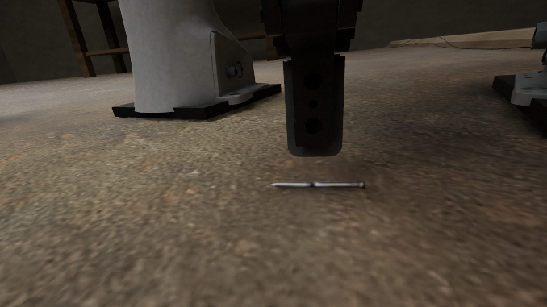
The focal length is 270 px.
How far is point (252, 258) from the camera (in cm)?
9.8
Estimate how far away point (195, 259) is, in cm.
10.0
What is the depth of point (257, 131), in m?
0.260
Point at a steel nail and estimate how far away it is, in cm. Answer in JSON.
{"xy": [349, 184], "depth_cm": 13.7}
